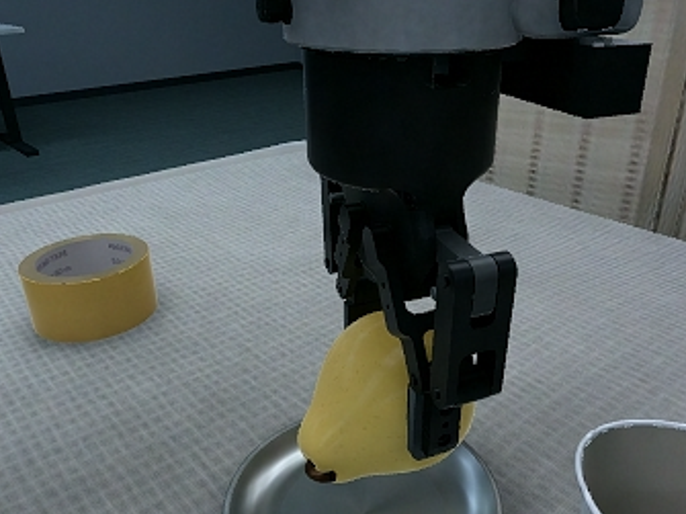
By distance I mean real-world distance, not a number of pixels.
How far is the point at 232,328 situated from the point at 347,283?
0.223 m

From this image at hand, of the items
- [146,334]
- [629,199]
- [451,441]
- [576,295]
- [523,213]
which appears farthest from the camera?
[629,199]

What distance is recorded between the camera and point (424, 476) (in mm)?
348

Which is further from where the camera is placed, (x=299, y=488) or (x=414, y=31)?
(x=299, y=488)

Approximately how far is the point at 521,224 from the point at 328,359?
0.455 meters

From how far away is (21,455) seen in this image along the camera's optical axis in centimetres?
38.0

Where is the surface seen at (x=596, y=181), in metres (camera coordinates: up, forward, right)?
(0.099, 0.802, 0.331)

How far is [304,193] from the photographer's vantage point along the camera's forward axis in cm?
80.2

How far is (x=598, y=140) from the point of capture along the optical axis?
30.84 inches

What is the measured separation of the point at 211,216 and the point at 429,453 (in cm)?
53.0

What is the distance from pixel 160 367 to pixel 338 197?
0.227m

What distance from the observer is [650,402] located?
1.321ft

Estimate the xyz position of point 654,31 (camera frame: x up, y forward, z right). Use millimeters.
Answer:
(257, 699, 355)

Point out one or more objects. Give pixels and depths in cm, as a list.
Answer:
- yellow tape roll [89,285]: 47.5 cm
- white cup [666,478]: 26.6 cm

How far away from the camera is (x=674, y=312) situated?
0.505 m

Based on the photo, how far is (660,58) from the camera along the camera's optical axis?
0.703 meters

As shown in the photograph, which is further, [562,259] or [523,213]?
[523,213]

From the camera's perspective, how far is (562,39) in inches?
9.10
